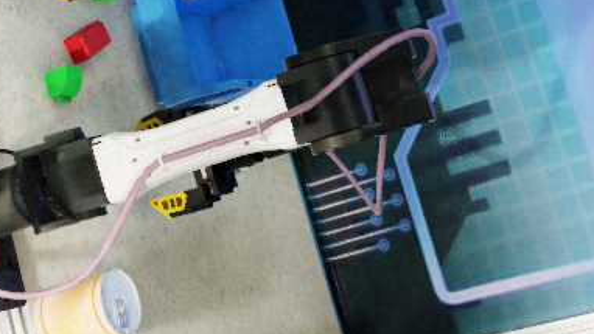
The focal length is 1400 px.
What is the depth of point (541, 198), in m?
1.88
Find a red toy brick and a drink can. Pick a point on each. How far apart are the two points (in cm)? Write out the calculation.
Red toy brick: at (84, 47), depth ~ 163.6 cm
Drink can: at (81, 308), depth ~ 138.7 cm
Difference in the image plane ~ 24.5 cm
Depth difference = 163.6 - 138.7 = 24.9 cm
Total distance = sqrt(difference in the image plane**2 + depth difference**2) = sqrt(24.5**2 + 24.9**2) = 34.9 cm
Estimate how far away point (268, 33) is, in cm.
191.9
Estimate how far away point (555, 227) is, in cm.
187.0
